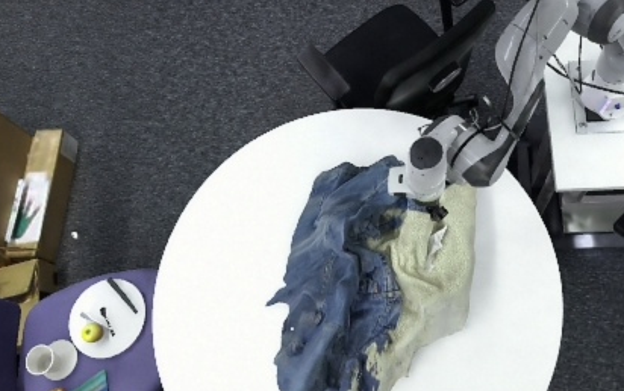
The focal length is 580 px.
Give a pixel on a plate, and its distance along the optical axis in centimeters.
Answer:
[99,299], 204.2 centimeters

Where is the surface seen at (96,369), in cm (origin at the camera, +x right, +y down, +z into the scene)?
(-69.2, 56.1, 196.4)

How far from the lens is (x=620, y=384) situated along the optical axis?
211.0 cm

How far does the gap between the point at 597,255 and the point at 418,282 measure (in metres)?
1.138

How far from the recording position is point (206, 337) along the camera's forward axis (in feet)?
5.706

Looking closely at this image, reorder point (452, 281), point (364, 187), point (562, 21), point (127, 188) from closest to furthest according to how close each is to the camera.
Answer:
1. point (562, 21)
2. point (452, 281)
3. point (364, 187)
4. point (127, 188)

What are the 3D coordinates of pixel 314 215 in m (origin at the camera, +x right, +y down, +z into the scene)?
(0.009, 0.061, 1.737)

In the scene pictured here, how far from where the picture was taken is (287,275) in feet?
5.719

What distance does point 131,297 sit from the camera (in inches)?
79.38

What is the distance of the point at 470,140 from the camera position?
3.918 feet

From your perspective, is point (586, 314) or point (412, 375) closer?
point (412, 375)

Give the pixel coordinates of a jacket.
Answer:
(370,281)

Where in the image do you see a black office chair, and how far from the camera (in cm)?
(405, 73), 165.3 cm

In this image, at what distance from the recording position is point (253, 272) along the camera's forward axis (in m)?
1.782

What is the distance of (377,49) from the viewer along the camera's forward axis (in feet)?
7.489

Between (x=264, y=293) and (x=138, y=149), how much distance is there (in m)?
1.424

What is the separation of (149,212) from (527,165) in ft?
5.591

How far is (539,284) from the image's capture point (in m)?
1.603

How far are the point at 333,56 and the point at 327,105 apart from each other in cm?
48.0
